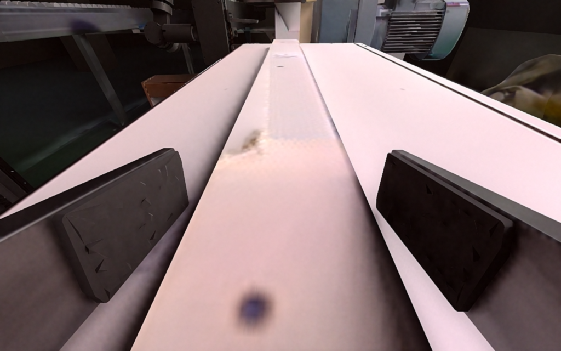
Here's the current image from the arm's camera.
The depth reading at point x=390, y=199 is 0.072 m.
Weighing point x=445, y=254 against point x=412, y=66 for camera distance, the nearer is point x=445, y=254.
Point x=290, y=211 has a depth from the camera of 0.065 m.
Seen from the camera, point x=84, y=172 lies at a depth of 0.112 m.
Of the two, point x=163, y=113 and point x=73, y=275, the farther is point x=163, y=113.
